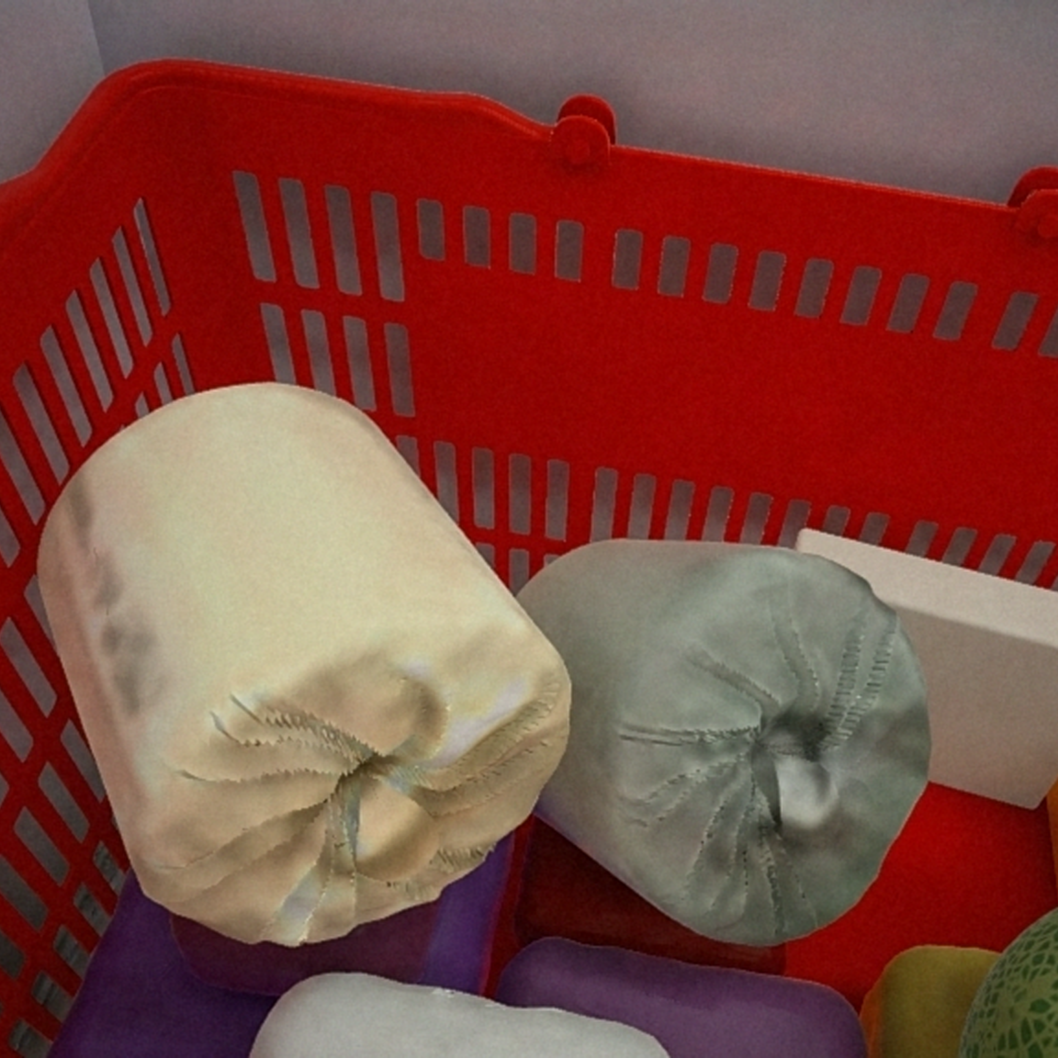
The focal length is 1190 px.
Question: How long is the beige wrapped roll at <250, 630>, as best you can tell?
Options: 0.295 meters | 0.140 meters | 0.066 meters
Answer: 0.140 meters

Question: the beige wrapped roll at <250, 630> how wide
Options: 0.045 meters | 0.098 meters | 0.021 meters | 0.211 meters
Answer: 0.098 meters

Question: If you measured straight from the red plastic basket at <713, 406> to the grey wrapped roll at <680, 730> with a ruler, what would you get?
Options: 0.493 meters | 0.153 meters | 0.275 meters
Answer: 0.153 meters

Question: Compare the red plastic basket at <713, 406> with the beige wrapped roll at <250, 630>: which one is closer to the camera?
Options: the red plastic basket | the beige wrapped roll
Answer: the beige wrapped roll

